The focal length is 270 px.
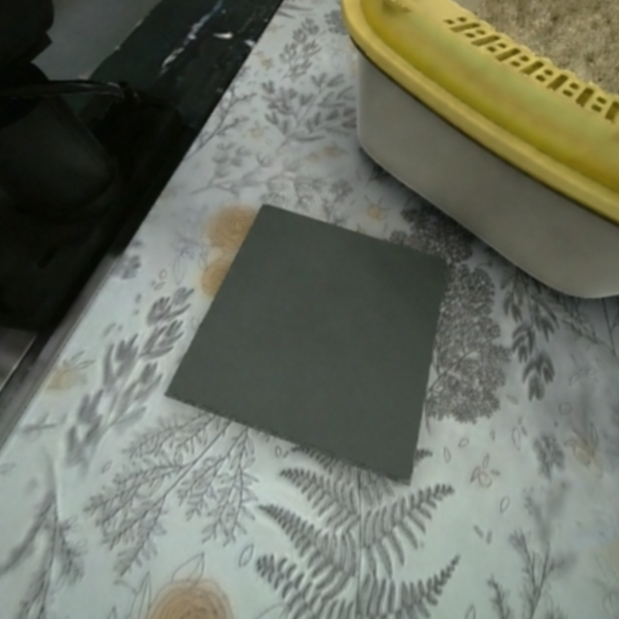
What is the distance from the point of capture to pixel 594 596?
0.445 feet

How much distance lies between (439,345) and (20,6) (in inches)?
9.87

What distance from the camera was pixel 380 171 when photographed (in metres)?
0.22

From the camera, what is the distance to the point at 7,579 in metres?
0.14

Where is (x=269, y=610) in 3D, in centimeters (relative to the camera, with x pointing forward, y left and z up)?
(13.4, 1.8, -13.8)

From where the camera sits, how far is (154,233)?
7.71 inches

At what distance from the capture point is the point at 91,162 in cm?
16.9

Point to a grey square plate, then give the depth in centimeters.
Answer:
[316, 318], 15.4 centimeters

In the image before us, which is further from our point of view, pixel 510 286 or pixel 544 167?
pixel 510 286

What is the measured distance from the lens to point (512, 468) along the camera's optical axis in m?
0.15

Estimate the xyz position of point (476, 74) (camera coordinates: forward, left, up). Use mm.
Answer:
(114, -75, 106)

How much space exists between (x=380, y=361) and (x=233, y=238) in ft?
0.43

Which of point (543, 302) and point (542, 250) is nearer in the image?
point (542, 250)

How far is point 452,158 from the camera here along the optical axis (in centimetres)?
15.0

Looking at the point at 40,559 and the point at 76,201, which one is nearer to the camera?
the point at 40,559

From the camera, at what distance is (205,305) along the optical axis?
179 millimetres

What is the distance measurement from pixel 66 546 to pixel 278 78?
0.36 metres

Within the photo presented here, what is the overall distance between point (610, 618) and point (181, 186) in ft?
1.16
